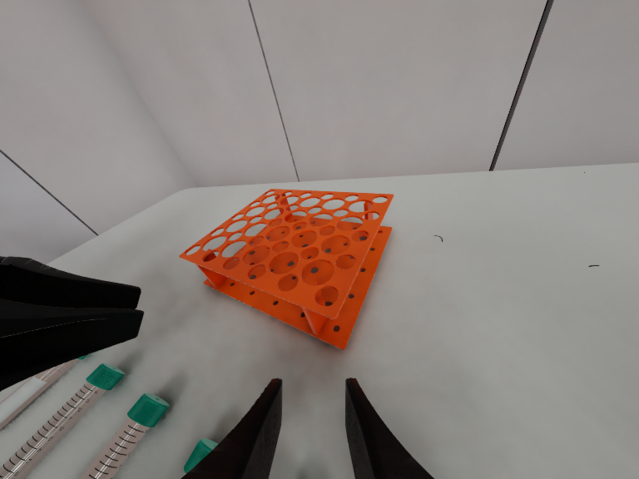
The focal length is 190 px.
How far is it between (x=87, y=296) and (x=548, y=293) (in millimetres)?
382

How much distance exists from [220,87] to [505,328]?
2.085ft

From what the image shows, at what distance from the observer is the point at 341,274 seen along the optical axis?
15.5cm

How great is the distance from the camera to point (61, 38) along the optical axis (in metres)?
0.42

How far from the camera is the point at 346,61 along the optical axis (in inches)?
13.14

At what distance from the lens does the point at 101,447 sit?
5.74 inches

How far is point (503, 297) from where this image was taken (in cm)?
17.2

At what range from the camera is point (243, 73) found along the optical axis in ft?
1.34

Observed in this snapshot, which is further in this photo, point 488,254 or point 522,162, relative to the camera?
point 522,162

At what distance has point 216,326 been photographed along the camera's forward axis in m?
0.21

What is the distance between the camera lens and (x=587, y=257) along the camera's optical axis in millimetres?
185

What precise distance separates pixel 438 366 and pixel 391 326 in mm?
41

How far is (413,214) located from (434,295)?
144mm

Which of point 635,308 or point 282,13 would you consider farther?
point 282,13

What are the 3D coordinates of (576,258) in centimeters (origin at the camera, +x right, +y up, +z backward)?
(24.8, -1.8, -18.7)

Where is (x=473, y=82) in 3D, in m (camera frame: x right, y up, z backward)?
(0.236, 0.241, -0.296)

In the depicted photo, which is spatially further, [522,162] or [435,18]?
[522,162]
